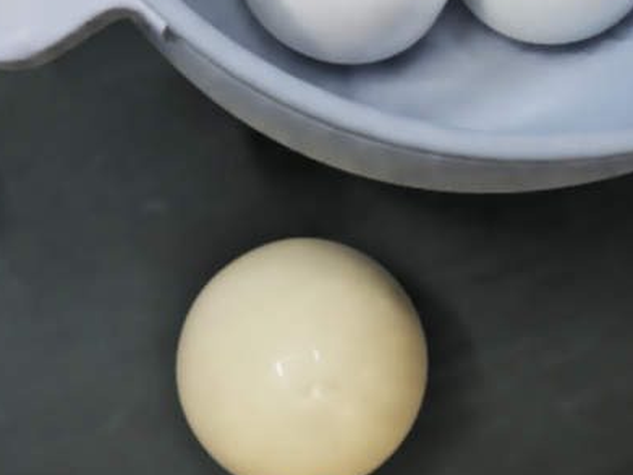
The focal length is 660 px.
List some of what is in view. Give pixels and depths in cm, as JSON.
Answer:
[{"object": "cream-yellow egg", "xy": [297, 367], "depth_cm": 8.4}]

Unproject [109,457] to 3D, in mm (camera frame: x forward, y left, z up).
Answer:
(114, 37, -39)

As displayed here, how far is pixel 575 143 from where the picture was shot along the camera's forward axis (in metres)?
0.069

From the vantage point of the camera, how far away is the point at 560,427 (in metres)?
0.118

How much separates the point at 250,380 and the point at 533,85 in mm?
75

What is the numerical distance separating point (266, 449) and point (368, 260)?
3.5cm

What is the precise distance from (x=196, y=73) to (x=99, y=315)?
5.8 cm

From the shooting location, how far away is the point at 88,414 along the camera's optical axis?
0.115 metres

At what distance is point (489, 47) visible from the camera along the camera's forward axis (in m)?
0.124

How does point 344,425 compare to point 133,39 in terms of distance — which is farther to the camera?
point 133,39

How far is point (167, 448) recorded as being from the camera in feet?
0.375

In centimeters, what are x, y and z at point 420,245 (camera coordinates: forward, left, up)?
(12.2, -1.9, -0.2)

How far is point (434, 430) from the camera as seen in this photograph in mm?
117

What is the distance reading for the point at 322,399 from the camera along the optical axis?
8.4 centimetres

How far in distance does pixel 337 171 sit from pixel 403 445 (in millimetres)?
51

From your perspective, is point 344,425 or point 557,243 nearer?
point 344,425

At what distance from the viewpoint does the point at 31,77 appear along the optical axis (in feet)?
0.403
